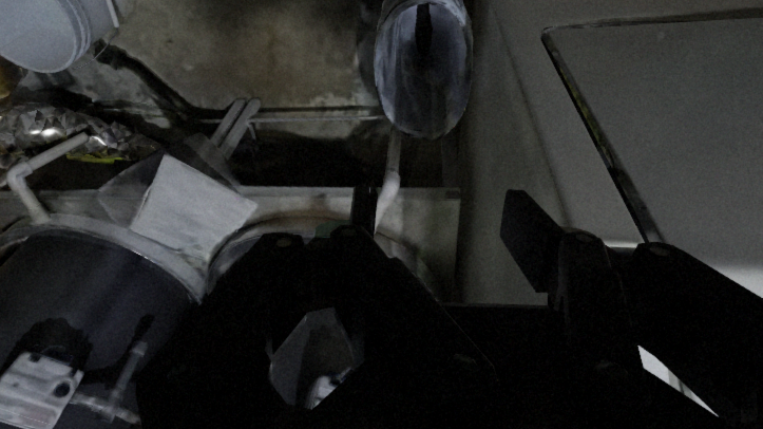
Operator: Does point (757, 161) lie left or right of the jaws?
Robot: right
Operator: Which horizontal and vertical shift centers the end effector on point (754, 227) (inches)?
Robot: right by 9.6 inches / down by 2.6 inches
Operator: Determine the axial distance between the fingertips and point (757, 161). Answer in inches.
Robot: approximately 6.9 inches
Operator: To grab point (716, 125), do I steer left or right?
Robot: right
